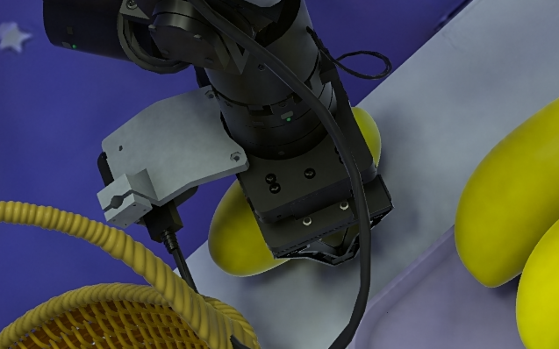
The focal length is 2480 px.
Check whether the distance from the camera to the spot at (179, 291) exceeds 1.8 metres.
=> No.
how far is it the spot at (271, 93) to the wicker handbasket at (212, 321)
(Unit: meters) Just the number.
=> 0.12
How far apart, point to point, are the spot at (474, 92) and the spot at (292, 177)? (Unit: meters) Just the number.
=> 0.14
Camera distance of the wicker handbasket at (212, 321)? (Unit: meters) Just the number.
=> 1.21
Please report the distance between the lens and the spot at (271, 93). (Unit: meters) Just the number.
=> 1.20
